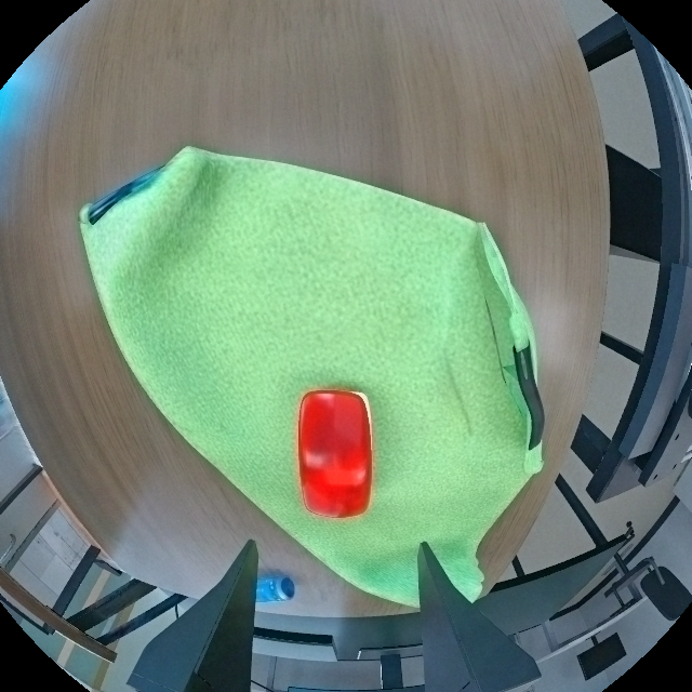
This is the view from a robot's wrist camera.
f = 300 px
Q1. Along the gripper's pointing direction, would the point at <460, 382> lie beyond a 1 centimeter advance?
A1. Yep

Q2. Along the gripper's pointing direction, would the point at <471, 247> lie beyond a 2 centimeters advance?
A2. Nope

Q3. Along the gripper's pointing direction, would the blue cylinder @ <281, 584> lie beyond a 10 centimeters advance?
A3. Nope

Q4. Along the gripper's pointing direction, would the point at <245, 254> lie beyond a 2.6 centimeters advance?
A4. Nope

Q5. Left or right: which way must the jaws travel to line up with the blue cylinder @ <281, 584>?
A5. Left

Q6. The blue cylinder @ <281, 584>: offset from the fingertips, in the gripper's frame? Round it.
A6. 2 inches to the left, 4 inches down, 2 inches forward

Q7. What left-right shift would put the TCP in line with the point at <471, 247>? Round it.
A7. 2 inches to the right

